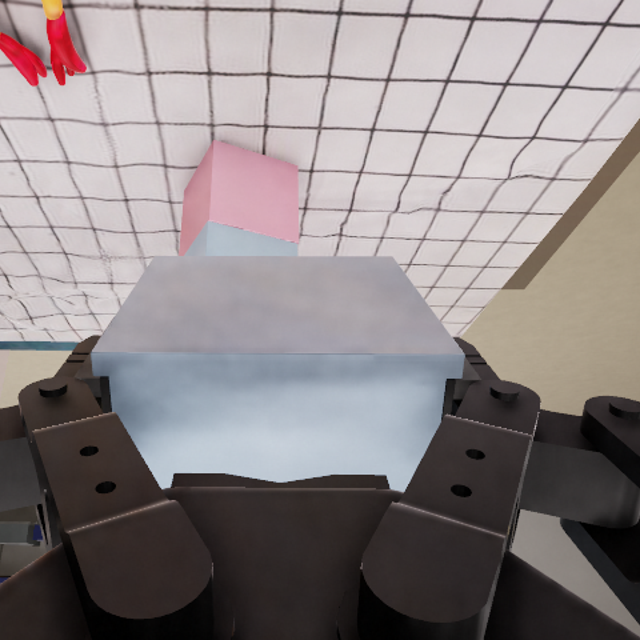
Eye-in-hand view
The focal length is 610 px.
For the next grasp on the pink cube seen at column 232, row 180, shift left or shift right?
Left for the pink cube seen at column 232, row 180.
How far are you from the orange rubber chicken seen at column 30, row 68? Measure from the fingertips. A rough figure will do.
I estimate 31 centimeters.
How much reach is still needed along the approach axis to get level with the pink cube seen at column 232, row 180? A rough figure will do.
The pink cube seen at column 232, row 180: 31 centimeters.
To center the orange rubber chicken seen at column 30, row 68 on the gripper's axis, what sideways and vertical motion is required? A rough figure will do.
The gripper should go 15 centimeters to the left and 7 centimeters up.
